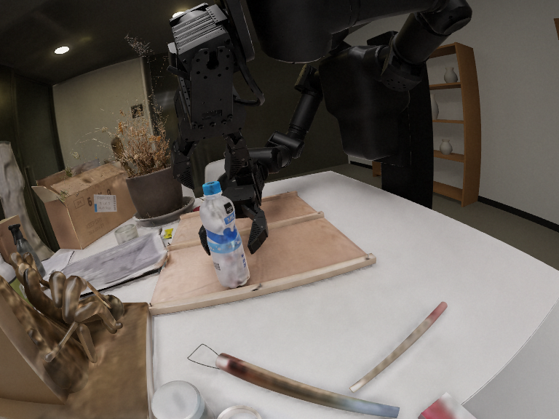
For this photo, is the white ring seen at (231, 412) or the grey printed paper sheets seen at (138, 250) closer to the camera? Return JSON.

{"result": "white ring"}

From the camera, how far is the white drink bottle seen at (228, 274) (m)? No need to be exact. Return JSON.

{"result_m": 0.44}

Next: the grey pot saucer seen at (185, 203) or the dark grey pot seen at (160, 186), which is closer to the camera? Return JSON.

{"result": "dark grey pot"}

Distance, the grey printed paper sheets seen at (138, 250) to the white ring seen at (231, 412) (m)? No need to be exact. Return JSON.

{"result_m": 0.56}

From the viewpoint of this shot, is the spot at pixel (33, 337) under 0.13m away? Return JSON.

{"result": false}

Depth to the spot at pixel (216, 99), please. Give it in m. No need to be exact. Return JSON.

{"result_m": 0.21}

